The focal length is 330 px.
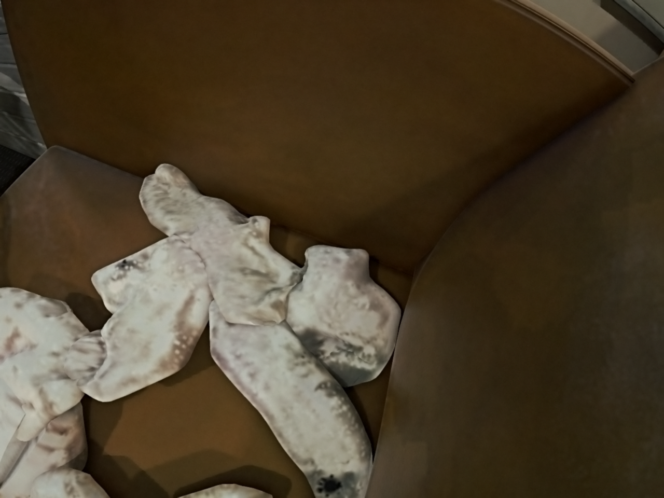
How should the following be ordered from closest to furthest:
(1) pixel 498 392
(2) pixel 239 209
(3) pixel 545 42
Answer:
(1) pixel 498 392 < (3) pixel 545 42 < (2) pixel 239 209

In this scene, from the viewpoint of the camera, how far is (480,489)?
84 mm

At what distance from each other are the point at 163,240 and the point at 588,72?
1.005 ft

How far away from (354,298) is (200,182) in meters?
0.181

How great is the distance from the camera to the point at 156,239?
0.904 ft

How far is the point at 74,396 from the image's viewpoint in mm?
143

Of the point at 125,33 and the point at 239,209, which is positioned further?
the point at 239,209

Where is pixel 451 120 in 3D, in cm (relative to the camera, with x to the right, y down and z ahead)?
(7.4, -8.0, 18.7)

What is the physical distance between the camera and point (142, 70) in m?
0.203

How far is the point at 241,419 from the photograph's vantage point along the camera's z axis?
21.2cm

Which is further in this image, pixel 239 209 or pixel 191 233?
pixel 239 209

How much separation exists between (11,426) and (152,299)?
13.5 cm

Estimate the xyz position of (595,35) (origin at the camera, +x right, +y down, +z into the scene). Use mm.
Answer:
(341, -276, 273)

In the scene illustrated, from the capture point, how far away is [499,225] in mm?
170

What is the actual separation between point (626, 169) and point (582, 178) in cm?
2.6

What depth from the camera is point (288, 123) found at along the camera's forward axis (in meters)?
0.221

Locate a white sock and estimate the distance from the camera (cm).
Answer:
(24, 315), 14.9 cm

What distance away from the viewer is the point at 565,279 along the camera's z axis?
0.106m
